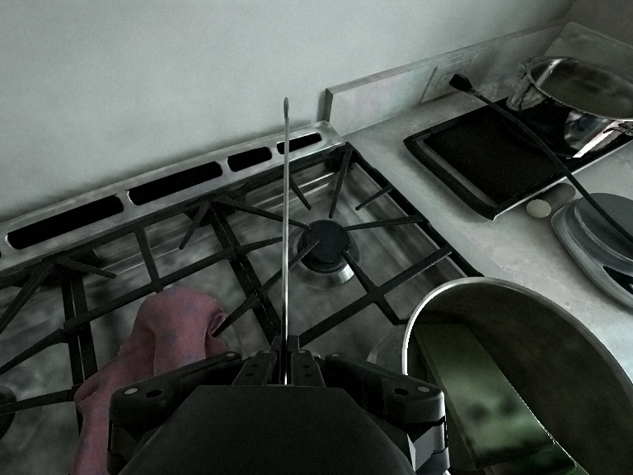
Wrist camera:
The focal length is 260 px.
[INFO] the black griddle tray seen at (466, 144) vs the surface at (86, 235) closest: The surface at (86, 235).
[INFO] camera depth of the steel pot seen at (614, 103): 570 mm.
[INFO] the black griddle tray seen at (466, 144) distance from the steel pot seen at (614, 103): 301 mm.
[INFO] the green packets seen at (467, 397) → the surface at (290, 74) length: 469 mm.
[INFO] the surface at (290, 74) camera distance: 412 mm.
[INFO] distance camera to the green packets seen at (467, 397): 230 mm.
